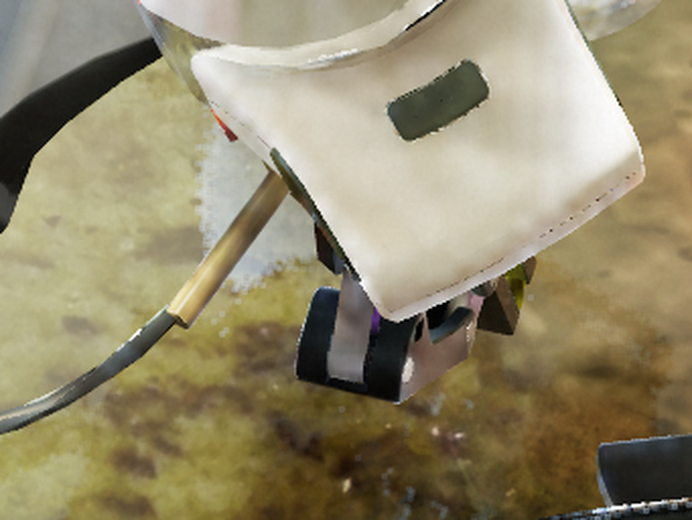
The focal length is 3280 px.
What's the distance from my viewpoint to point x=656, y=120 (cm)? Digits only.
Answer: 98.4
Straight-line distance, point x=589, y=139 to point x=632, y=29 (cm)? Digits only.
Answer: 32.7
distance from camera to point x=518, y=242 (cm)? Digits only.
Answer: 67.4
what's the real distance point x=61, y=328 to point x=183, y=163
Report lengths in cm. Digits only.
Answer: 6.2
Tell me the distance between the camera and point x=61, y=328. Report lengths in cm. Digits only.
Answer: 96.1
I'm trying to tell which is farther from the camera, point x=429, y=295 or point x=632, y=29.
Answer: point x=632, y=29
